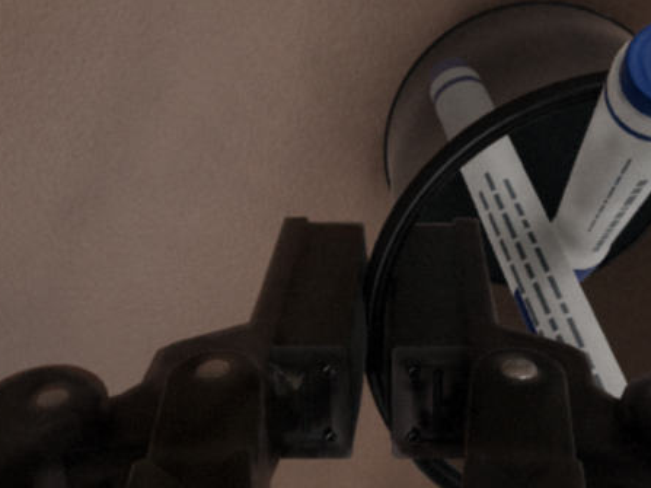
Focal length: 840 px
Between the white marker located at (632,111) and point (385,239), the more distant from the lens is point (385,239).
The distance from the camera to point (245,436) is 9.6 centimetres.
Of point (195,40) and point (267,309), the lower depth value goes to point (267,309).
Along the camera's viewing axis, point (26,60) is 25.4 centimetres out.
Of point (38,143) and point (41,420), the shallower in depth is point (41,420).
